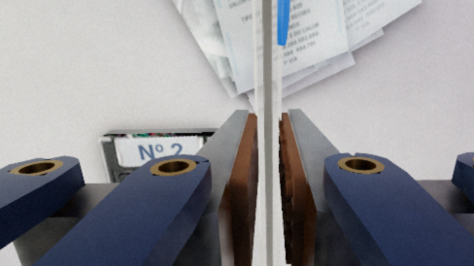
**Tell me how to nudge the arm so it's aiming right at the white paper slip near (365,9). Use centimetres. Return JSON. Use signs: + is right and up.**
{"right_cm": 6.3, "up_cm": 5.2}

